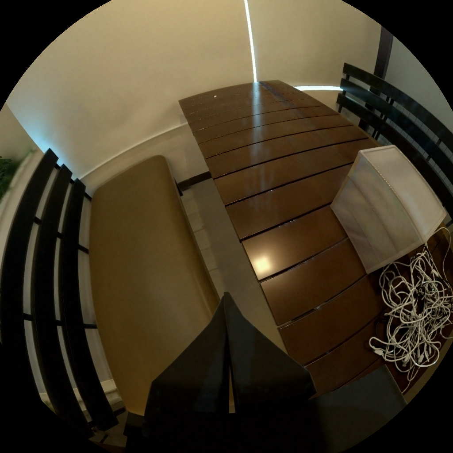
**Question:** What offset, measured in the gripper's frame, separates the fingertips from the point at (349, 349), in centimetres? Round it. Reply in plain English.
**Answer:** 21 centimetres right, 19 centimetres down and 2 centimetres forward in the hand's frame.

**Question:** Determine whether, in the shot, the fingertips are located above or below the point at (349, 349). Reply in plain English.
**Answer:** The fingertips appear above the point at (349, 349) in the shot.

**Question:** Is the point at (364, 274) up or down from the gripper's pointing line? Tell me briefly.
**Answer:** It's down in the gripper's frame.

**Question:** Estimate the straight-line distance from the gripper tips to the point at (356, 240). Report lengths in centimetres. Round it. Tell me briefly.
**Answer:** 30 centimetres in a straight line.

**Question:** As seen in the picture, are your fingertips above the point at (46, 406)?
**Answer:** Yes.

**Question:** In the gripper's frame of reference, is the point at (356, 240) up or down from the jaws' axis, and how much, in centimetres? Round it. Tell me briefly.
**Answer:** Move the gripper 4 centimetres down.

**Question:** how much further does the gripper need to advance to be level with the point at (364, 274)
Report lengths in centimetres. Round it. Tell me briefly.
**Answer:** Around 12 centimetres forward.

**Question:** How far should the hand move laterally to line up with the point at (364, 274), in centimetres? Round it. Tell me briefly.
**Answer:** Should be 27 centimetres right.

